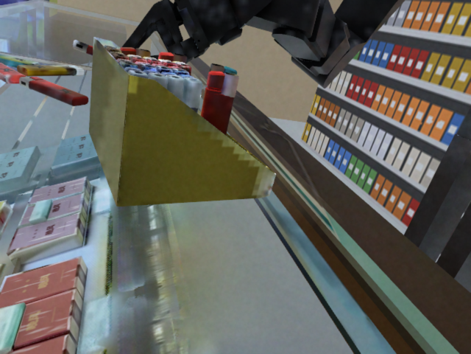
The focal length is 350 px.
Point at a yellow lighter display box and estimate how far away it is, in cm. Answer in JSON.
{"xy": [165, 130], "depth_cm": 21.0}
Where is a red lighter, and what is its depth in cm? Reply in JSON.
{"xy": [76, 44], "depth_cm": 39.9}
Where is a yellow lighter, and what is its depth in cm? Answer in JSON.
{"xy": [43, 68], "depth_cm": 44.2}
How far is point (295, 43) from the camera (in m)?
0.463
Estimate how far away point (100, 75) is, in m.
0.259
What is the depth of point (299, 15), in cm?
41.6
